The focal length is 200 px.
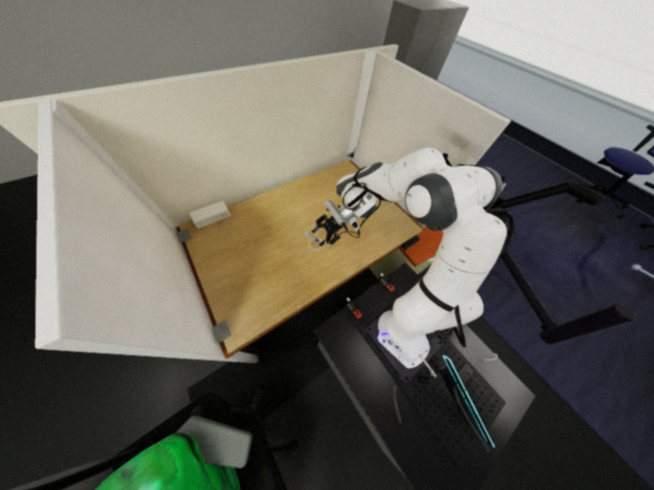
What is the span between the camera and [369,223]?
3.895ft

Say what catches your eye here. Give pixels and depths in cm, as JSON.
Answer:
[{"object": "white box", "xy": [220, 210], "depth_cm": 108.3}]

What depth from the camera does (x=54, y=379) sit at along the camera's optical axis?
1284 millimetres

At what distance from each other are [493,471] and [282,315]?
1.637 m

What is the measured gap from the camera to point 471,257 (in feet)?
1.333

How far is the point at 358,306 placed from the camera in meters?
0.941

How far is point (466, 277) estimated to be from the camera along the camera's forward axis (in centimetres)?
43.2

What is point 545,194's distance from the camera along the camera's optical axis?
1.052 metres

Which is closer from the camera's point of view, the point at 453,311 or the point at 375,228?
the point at 453,311

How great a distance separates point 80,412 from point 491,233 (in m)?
2.235

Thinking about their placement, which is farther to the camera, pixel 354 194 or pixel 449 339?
pixel 449 339

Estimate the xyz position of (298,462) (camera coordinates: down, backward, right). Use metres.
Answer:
(1.269, -1.178, -0.166)

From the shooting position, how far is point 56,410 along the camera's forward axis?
3.973ft

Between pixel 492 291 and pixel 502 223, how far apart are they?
191.5 cm

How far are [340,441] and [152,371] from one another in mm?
1303

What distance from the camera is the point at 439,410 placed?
750mm

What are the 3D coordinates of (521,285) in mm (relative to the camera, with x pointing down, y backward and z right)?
(118, -591, 567)

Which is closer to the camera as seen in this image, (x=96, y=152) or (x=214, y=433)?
(x=96, y=152)
